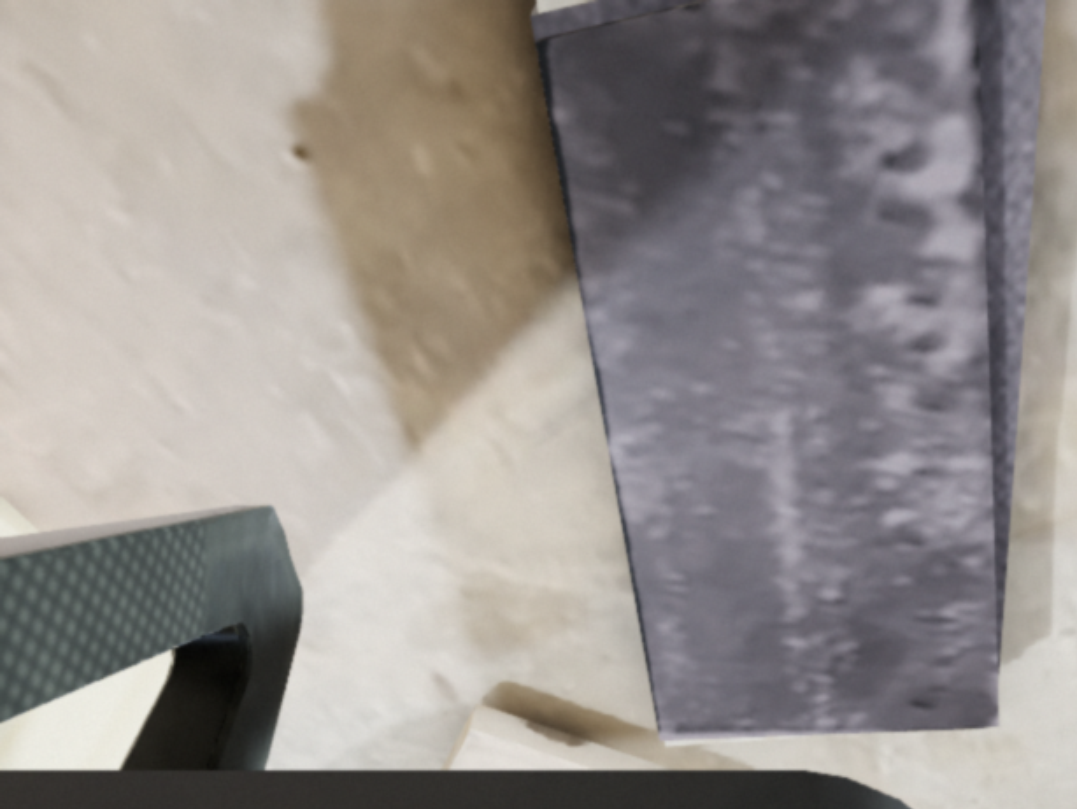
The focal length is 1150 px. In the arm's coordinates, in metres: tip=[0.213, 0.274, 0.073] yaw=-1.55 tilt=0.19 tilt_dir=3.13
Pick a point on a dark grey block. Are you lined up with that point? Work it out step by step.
Dark grey block: pixel (848, 578)
Going straight down, the gripper lands at: (732, 284)
Error right in the image ≈ 0.022 m
Error up in the image ≈ -0.056 m
Image right, in the arm's axes = (cos(yaw), sin(yaw)) = (cos(-1.55), sin(-1.55)) = (0.021, -1.000)
Image up, in the arm's axes = (-sin(yaw), cos(yaw)) = (1.000, 0.021)
Move = error right × image right + error up × image up = 0.022 × (0.021, -1.000) + (-0.056) × (1.000, 0.021) = (-0.056, -0.023) m
New position = tip + move = (0.213, 0.274) + (-0.056, -0.023) = (0.157, 0.251) m
Length of the move = √((-0.056)² + (-0.023)²) = 0.061 m
Lined up (within 0.02 m)? 0.061 ≥ 0.02, so no
